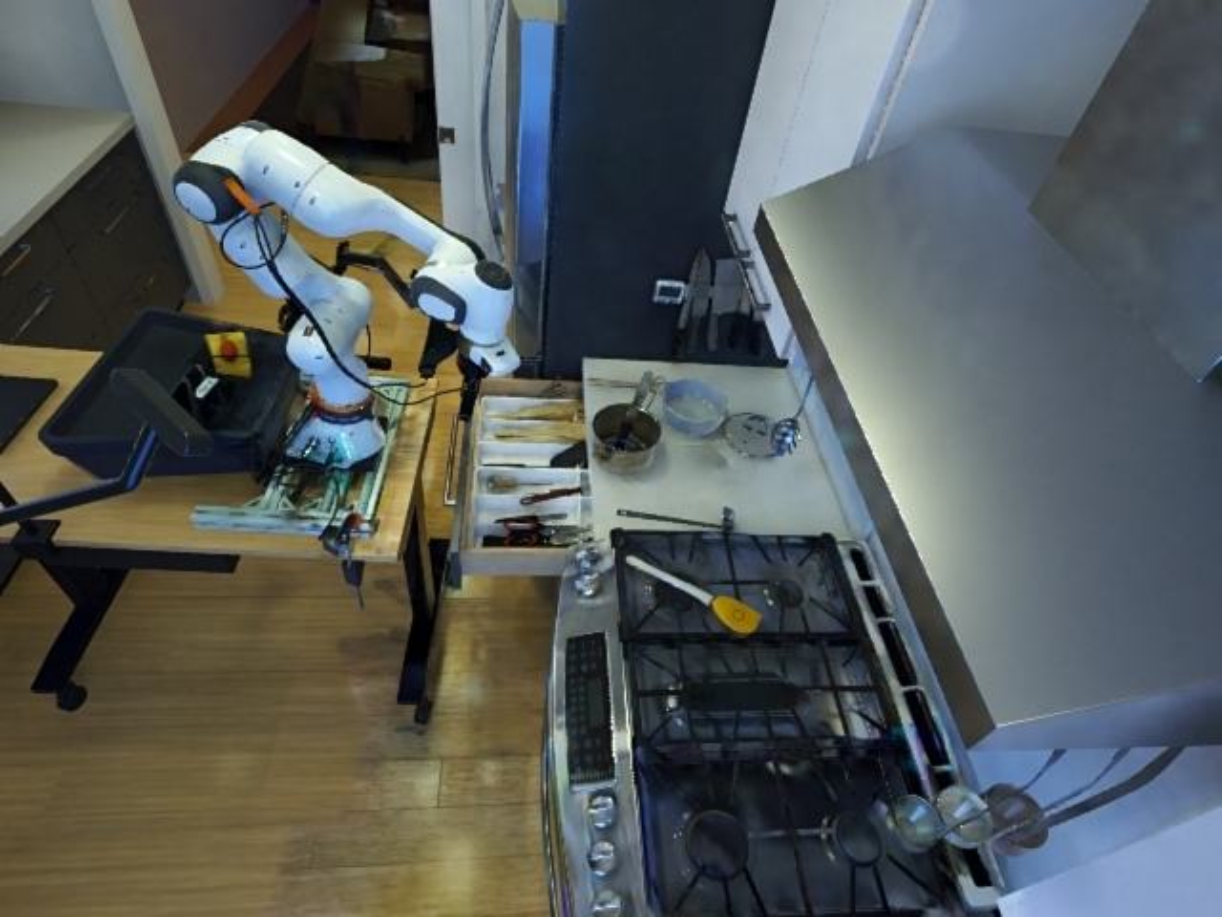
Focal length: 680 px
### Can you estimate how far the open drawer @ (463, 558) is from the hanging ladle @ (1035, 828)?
approx. 1.19 m

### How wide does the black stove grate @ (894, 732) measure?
approx. 0.22 m

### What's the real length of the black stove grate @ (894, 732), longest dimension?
approx. 0.51 m

